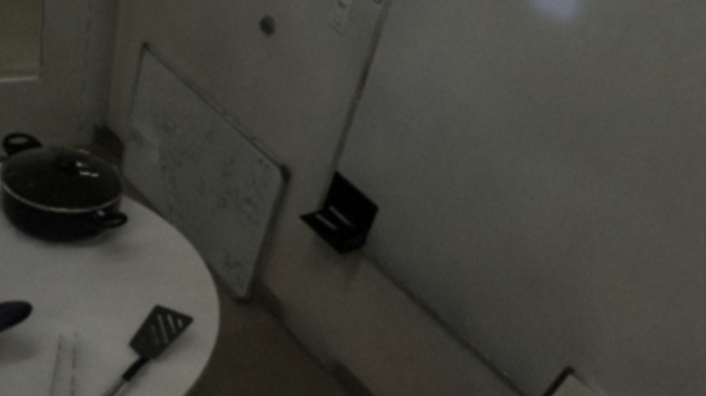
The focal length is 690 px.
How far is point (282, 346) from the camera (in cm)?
257.5
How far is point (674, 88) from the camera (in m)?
1.503
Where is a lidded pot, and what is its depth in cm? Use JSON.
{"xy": [67, 191], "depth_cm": 150.5}
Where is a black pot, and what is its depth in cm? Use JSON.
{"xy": [82, 227], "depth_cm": 152.7}
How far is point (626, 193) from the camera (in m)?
1.632
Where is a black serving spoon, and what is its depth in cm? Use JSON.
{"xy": [2, 315], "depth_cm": 126.0}
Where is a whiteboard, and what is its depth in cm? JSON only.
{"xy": [209, 194], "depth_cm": 266.7}
